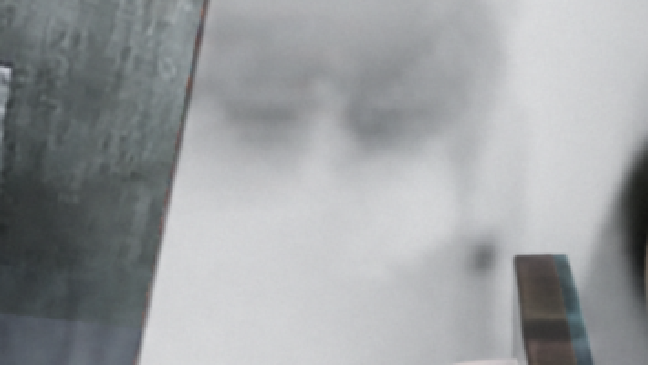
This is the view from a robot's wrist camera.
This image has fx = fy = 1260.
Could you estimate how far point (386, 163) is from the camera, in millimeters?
The camera is 179 mm from point (386, 163).
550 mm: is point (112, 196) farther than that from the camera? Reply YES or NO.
YES
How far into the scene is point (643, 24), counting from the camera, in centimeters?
About 17.7 cm from the camera.
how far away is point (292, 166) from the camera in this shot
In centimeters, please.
About 17.7 cm.
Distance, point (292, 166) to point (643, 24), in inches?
roughly 2.1 in
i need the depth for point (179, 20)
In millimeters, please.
Point (179, 20) sits about 1021 mm away.
